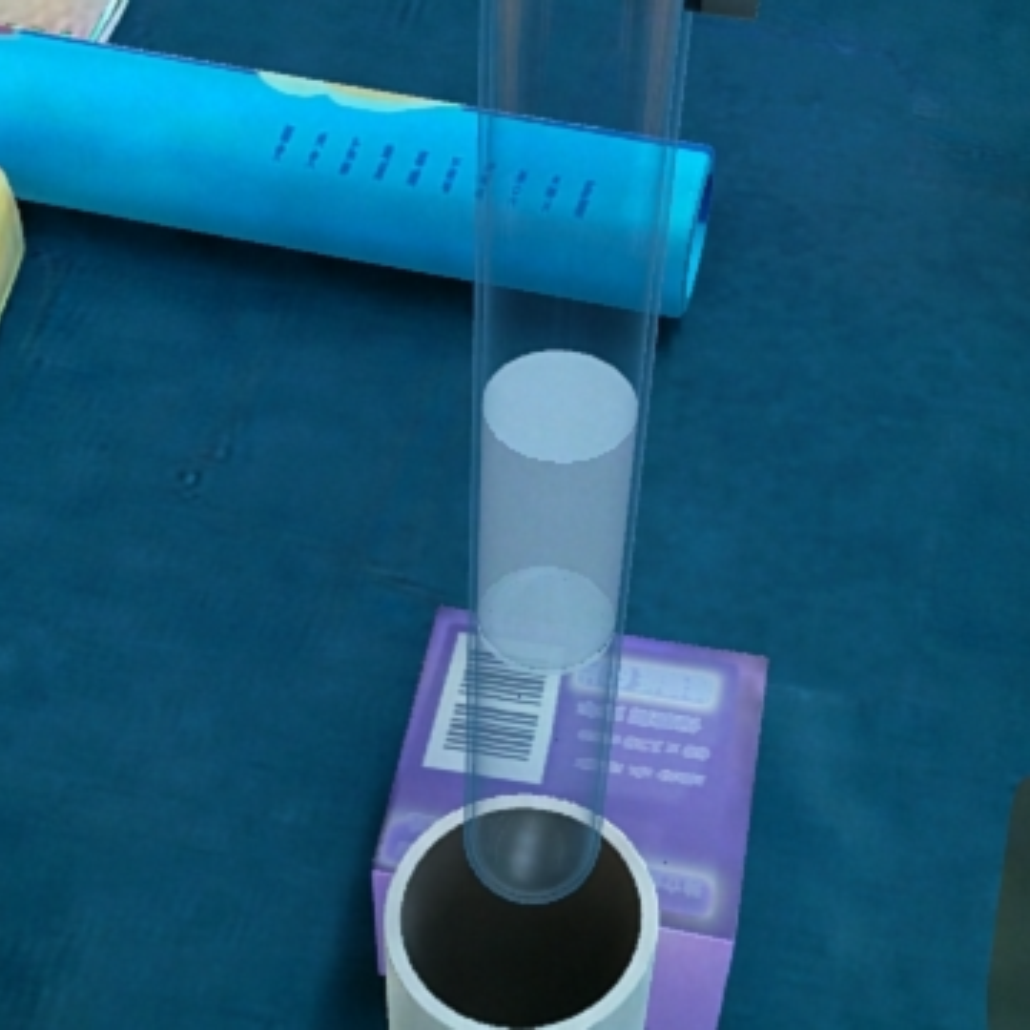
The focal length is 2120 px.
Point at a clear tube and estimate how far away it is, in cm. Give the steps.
Location: (556, 559)
Edge pixels: (472, 443), (643, 454)
Span in the image = sqrt((643 - 472)^2 + (454 - 443)^2) = 171 px
Real span ≈ 2.0 cm
Distance = focal length * real span / span in the image = 2120 * 2.0 / 171 = 24.8 cm
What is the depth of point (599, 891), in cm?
36.9
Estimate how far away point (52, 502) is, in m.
0.526
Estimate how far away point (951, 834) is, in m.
0.464
